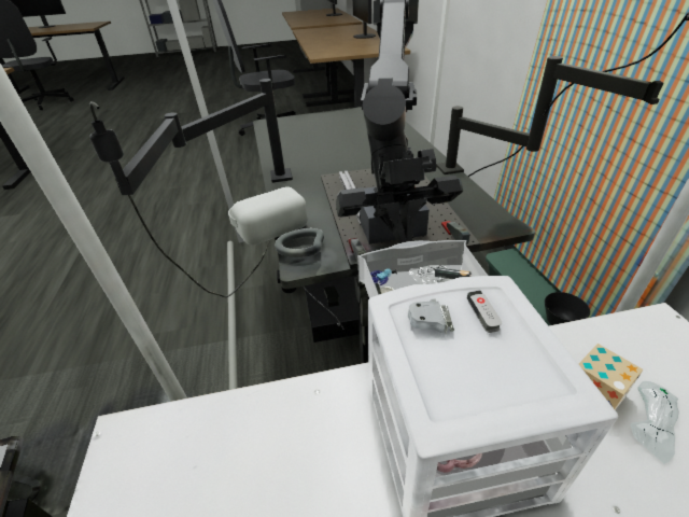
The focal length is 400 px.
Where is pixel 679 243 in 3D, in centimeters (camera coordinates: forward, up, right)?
(111.9, 4.1, 94.6)

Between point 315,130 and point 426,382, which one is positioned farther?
point 315,130

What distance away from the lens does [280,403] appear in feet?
1.836

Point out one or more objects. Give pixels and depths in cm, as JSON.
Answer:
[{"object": "flash disk", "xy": [484, 316], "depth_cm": 42.5}, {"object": "crumpled clear plastic wrapper", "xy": [658, 397], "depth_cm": 51.7}, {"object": "grey plug", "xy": [433, 312], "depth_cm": 42.7}, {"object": "headset", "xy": [257, 210], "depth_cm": 91.7}]

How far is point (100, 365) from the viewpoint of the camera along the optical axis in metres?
1.689

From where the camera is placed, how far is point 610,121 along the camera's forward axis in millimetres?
1278

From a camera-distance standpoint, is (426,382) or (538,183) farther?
(538,183)

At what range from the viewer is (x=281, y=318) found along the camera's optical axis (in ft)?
6.088

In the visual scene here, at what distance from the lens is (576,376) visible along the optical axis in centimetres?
37.2

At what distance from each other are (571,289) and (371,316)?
1.379 metres

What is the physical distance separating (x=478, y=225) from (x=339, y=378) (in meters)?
0.583

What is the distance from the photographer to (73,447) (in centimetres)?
140.8

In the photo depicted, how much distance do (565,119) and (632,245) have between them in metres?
0.517

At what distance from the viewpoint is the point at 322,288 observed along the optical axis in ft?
5.630

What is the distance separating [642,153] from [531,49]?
2.611 ft

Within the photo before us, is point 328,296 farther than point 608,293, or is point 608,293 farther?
point 608,293

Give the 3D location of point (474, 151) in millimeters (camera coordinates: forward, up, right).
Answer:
(2362, 638, 772)

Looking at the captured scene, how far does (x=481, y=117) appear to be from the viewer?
2.216m
